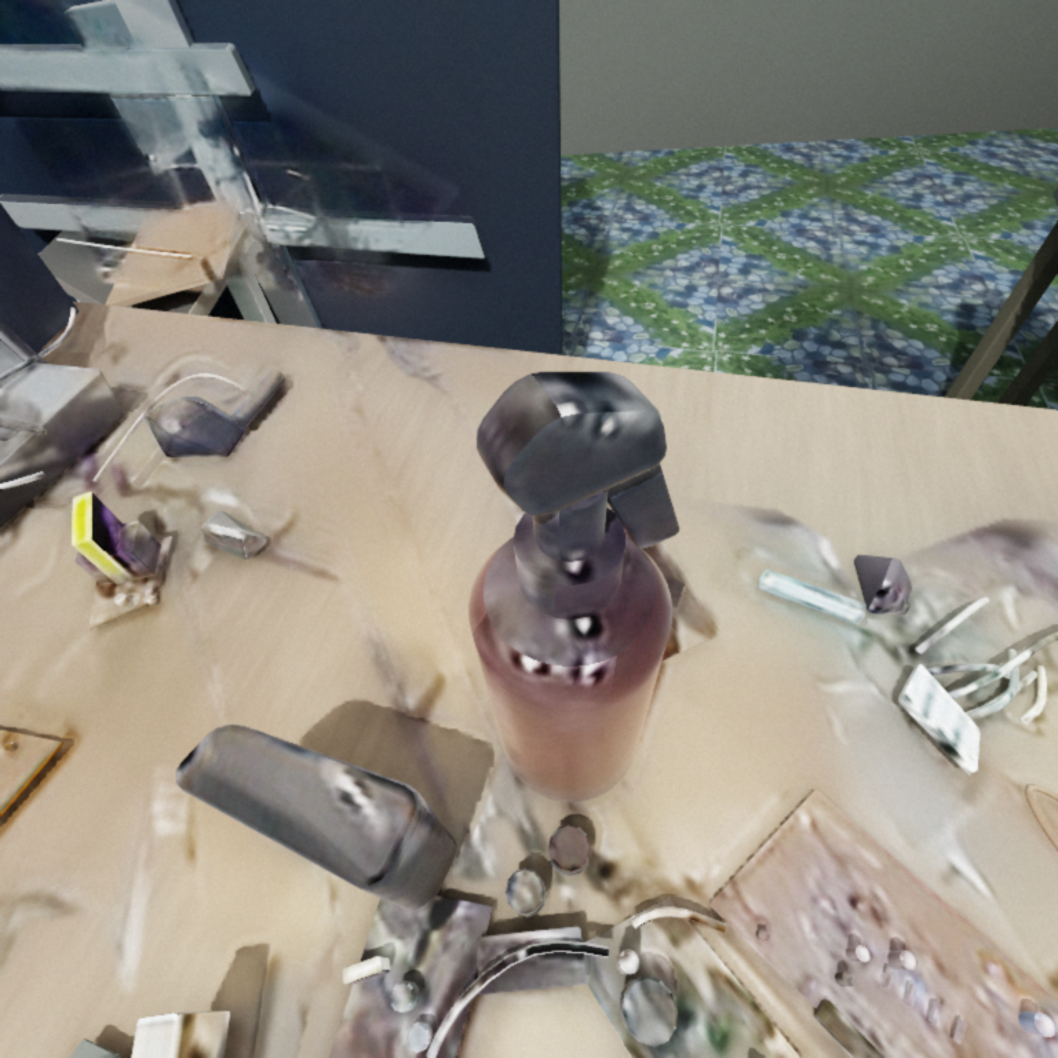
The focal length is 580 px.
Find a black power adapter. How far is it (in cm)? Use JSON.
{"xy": [299, 802], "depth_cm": 18.1}
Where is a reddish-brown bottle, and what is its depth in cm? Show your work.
Location: (601, 685)
Opposite edges: (482, 669), (658, 669)
Size in the image = 658 − 482 = 176 px
True size ≈ 5.1 cm
Distance from the camera = focal length × true size ÷ size in the image = 580 × 5.1 ÷ 176 = 16.8 cm
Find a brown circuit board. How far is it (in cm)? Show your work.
Location: (874, 926)
Opposite edges: (833, 1037), (949, 905)
Size in the image = √((949 − 833)² + (1037 − 905)²) = 176 px
True size ≈ 6.5 cm
Distance from the camera = focal length × true size ÷ size in the image = 580 × 6.5 ÷ 176 = 21.4 cm
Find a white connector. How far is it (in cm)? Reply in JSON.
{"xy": [965, 737], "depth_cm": 24.3}
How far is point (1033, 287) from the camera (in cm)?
117.2
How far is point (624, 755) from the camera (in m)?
0.219
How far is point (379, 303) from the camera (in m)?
1.173
